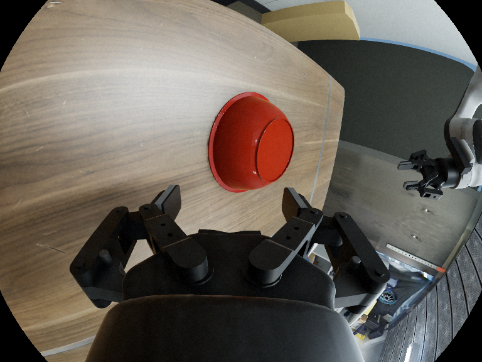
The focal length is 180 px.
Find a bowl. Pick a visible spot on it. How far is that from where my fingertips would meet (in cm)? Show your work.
Where the fingertips would meet: pixel (231, 193), depth ≈ 15.3 cm
Bowl: pixel (246, 146), depth ≈ 21.8 cm
Forward = object depth − fingertip depth = 21.8 − 15.3 = 6.5 cm
Right of the fingertips ≈ 1.4 cm
Down from the fingertips ≈ -5.2 cm
Total distance = √(forward² + right² + down²) = √(6.5² + 1.4² + (-5.2)²) = 8.4 cm
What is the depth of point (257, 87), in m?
0.258
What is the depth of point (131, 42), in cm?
11.7
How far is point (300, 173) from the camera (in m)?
0.470
